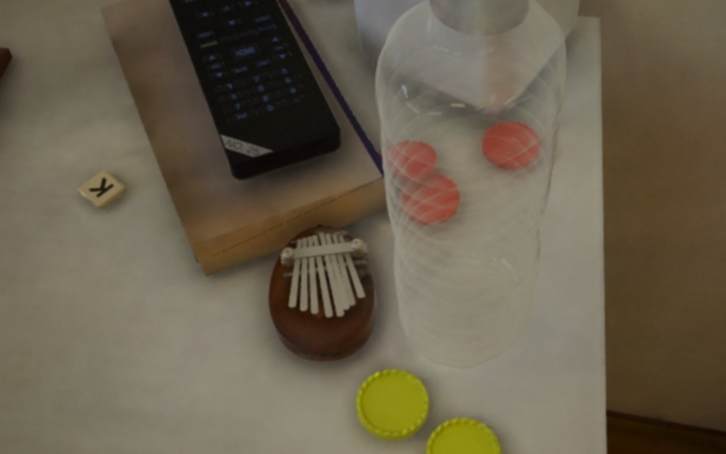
(1) Relative to the camera, is the black remote at (231, 34) farther off than the yellow disc at (398, 414)?
Solution: yes
(2) Depth-wise, which is further back, the clear bottle at (453, 253) or the brown kalimba at (304, 292)?
Solution: brown kalimba
(3) Depth reading at point (215, 217), in centimeters? Roughly is fine. Digits only.
Solution: 40
(4) Report the depth value at point (407, 389). I need it in centimeters. Roughly is fine. Digits only.
Solution: 37
